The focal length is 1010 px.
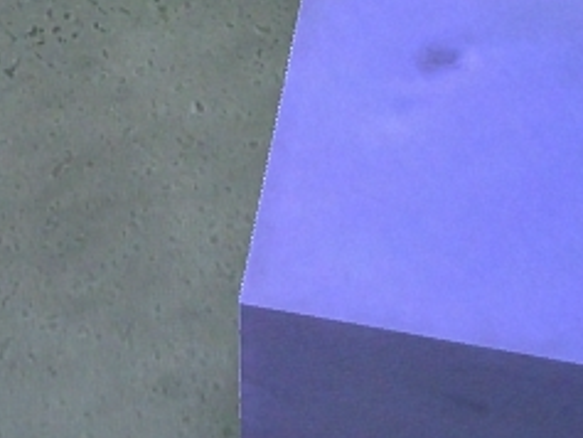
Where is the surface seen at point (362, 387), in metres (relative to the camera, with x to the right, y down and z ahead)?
(0.010, 0.023, 0.140)

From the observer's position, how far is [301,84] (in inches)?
5.65

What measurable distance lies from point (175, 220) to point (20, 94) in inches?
1.89

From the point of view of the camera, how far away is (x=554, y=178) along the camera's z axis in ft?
0.45

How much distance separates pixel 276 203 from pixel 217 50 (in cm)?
10.1

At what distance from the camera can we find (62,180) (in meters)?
0.21

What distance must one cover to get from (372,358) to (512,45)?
5.1 centimetres

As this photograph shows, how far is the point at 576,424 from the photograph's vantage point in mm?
139

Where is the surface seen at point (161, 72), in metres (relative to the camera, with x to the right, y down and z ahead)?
(-0.029, -0.032, 0.222)

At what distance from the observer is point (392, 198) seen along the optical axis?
13.4 cm

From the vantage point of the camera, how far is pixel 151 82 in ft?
0.72

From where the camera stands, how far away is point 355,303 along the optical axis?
0.13 m

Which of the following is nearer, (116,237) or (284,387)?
(284,387)

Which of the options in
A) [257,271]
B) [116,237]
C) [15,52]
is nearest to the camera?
[257,271]

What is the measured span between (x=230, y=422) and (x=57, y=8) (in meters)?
0.11

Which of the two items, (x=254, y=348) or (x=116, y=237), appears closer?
(x=254, y=348)

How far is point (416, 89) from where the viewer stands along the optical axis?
0.472 ft
